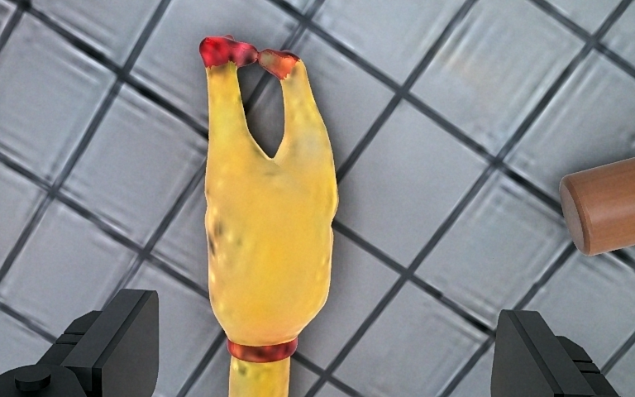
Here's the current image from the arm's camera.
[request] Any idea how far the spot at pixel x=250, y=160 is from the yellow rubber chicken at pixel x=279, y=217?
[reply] 22mm
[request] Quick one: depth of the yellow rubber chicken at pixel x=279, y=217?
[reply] 212mm
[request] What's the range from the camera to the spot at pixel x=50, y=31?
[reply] 236mm
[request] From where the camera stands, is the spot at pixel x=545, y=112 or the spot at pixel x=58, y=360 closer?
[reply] The spot at pixel x=58, y=360
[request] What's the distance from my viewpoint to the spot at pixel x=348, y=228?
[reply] 248mm
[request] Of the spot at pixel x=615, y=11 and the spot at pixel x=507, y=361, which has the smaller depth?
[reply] The spot at pixel x=507, y=361
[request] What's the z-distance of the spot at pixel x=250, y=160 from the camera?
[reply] 222mm
